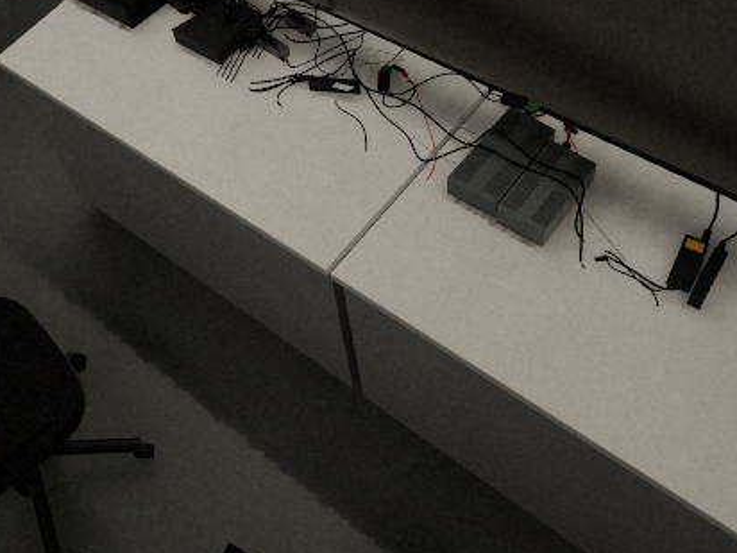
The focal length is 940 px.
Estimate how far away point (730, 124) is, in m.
2.020
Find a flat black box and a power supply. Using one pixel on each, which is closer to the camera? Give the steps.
Flat black box: at (213, 38), depth: about 241.1 cm
Power supply: at (533, 215), depth: about 192.0 cm
Depths: 192.0 < 241.1
Closer to the camera: power supply
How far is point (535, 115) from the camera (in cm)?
213.1
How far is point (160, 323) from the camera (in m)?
2.867
